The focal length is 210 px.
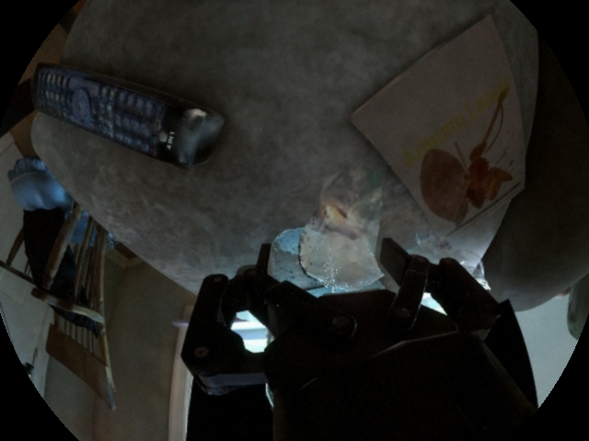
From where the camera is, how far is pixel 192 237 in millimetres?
229

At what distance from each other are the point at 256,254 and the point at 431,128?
226mm

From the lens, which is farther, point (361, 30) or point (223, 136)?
point (223, 136)

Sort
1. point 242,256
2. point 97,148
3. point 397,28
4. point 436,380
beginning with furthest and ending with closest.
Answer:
1. point 242,256
2. point 97,148
3. point 397,28
4. point 436,380

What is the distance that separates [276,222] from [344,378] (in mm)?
181

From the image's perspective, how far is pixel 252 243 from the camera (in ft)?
0.779

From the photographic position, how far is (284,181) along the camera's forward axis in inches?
6.88

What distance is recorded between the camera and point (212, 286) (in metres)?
0.098

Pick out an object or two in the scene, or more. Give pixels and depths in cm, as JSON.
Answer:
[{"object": "crumpled plastic bag", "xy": [330, 234], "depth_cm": 16.2}, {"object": "printed booklet", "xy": [468, 142], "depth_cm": 13.1}, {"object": "black remote control", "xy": [109, 109], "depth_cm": 8.8}, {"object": "wooden chair", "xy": [93, 270], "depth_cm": 38.4}]

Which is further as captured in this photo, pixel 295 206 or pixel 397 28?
pixel 295 206

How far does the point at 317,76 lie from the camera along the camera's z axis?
0.369 ft

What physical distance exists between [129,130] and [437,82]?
211 mm

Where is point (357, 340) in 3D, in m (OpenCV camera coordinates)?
(0.023, 0.044, 0.067)

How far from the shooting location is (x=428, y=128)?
0.418ft

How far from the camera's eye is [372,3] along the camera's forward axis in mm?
72

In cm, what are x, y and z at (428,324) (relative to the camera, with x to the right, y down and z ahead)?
(5.5, 4.3, 6.8)

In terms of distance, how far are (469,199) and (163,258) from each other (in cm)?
40.3

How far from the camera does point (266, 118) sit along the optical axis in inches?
5.26
